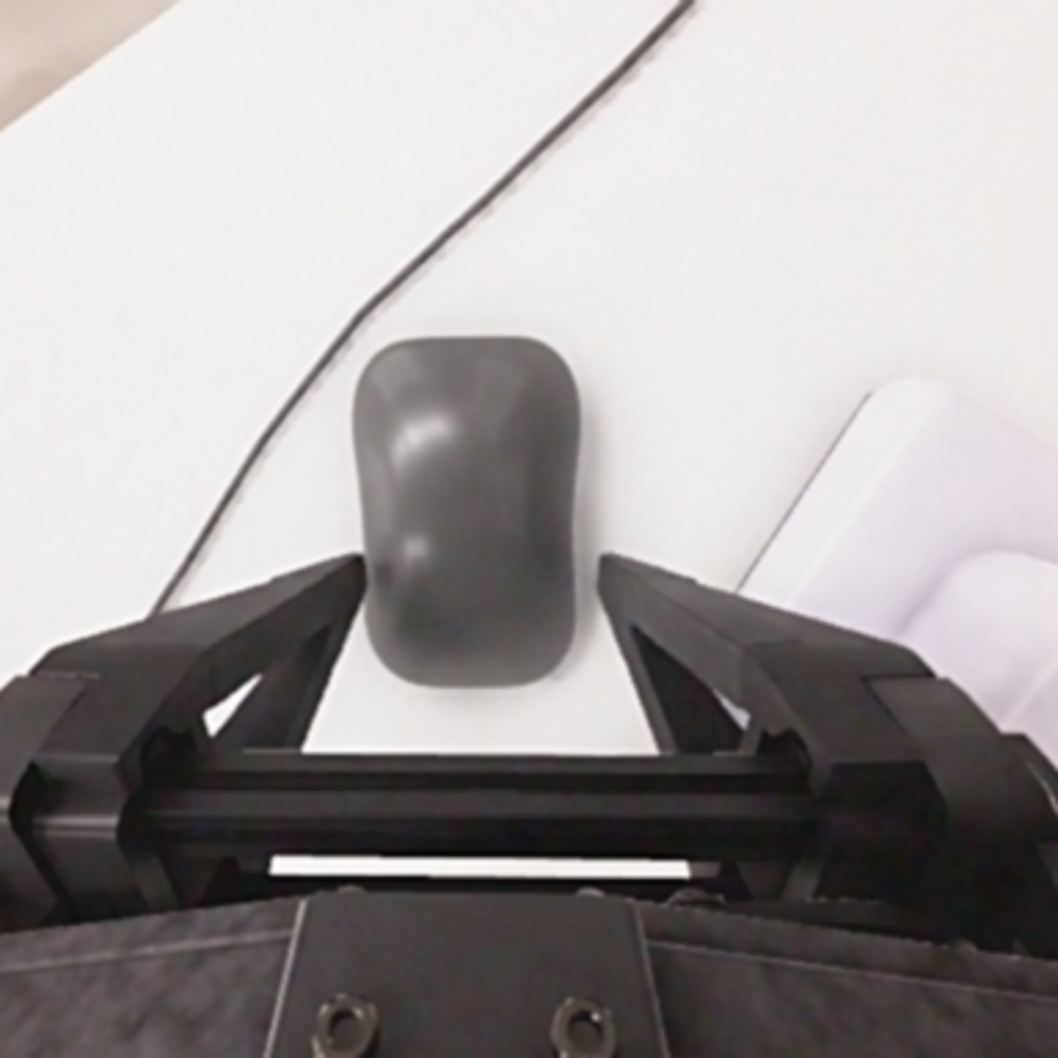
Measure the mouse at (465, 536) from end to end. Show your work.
Physical size ≈ 10.0 cm
Endpoints: (465, 336), (465, 688)
Apparent size = 688 − 336 = 352 px
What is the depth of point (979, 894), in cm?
7.8
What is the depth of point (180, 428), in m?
0.19
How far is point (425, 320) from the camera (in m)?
0.18
